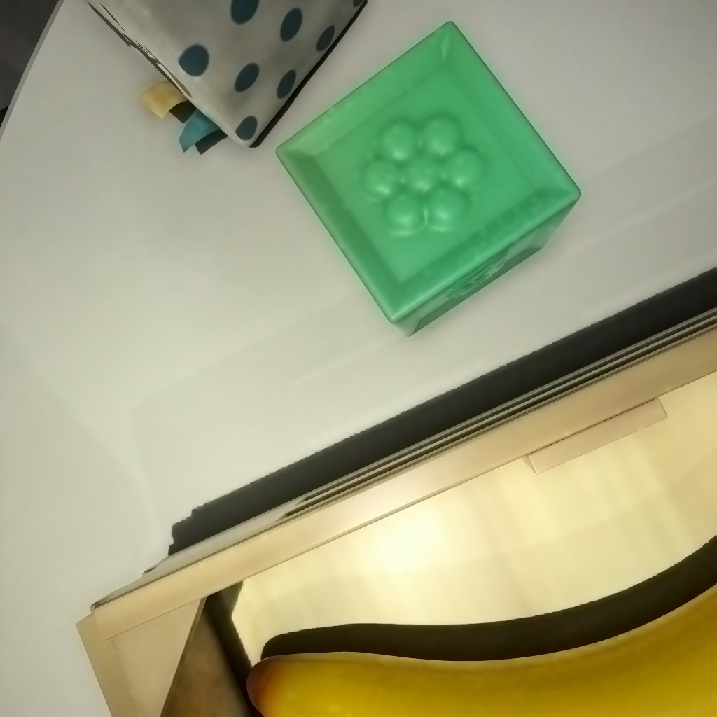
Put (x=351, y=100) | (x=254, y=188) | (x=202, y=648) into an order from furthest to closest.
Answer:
(x=254, y=188), (x=202, y=648), (x=351, y=100)

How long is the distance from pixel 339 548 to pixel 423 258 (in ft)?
0.33

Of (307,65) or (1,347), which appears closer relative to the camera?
(307,65)

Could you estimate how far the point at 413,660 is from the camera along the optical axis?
0.17 m

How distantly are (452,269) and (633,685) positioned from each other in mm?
114

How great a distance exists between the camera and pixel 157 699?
147 mm

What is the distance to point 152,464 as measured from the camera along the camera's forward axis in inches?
8.15

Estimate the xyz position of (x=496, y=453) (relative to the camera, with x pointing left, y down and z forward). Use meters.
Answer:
(-0.033, 0.022, 0.137)

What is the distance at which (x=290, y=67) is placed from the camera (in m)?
0.19

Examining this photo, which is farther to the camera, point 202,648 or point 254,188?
point 254,188

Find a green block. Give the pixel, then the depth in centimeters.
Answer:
(401, 157), 14.3 centimeters

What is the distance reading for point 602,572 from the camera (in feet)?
0.59

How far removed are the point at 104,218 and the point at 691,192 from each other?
200mm

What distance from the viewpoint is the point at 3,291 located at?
0.22m

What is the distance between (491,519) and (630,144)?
0.13m

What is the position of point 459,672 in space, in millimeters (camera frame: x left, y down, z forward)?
(-28, 88, 163)

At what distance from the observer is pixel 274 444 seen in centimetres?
20.1

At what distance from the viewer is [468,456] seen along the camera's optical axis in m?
0.14
